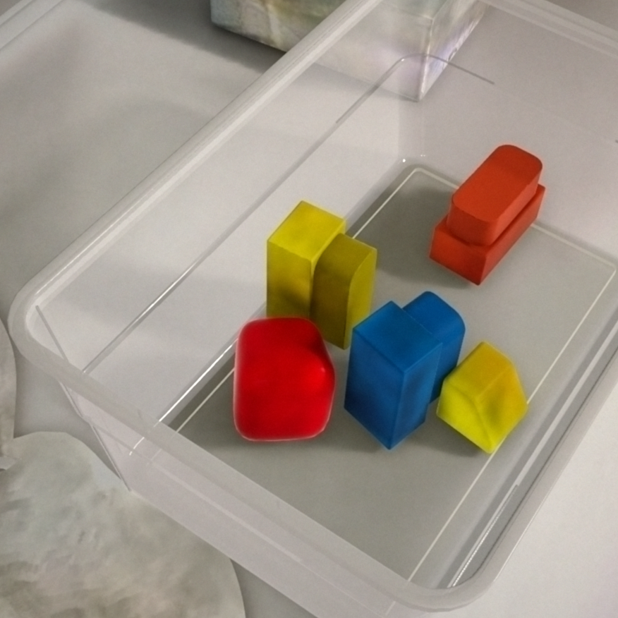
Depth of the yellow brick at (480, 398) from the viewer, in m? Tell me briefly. About 0.468 m.
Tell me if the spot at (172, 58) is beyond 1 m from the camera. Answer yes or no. No
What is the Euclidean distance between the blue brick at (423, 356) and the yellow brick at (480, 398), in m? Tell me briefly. That's roughly 0.046 m.
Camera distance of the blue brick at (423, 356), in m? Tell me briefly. Estimated at 0.439 m.
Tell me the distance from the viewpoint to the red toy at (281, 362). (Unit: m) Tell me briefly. The camera is 0.450 m from the red toy at (281, 362).
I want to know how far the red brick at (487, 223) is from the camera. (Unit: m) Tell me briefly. That's 0.516 m.
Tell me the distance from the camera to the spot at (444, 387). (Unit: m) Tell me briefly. Estimated at 0.475 m.
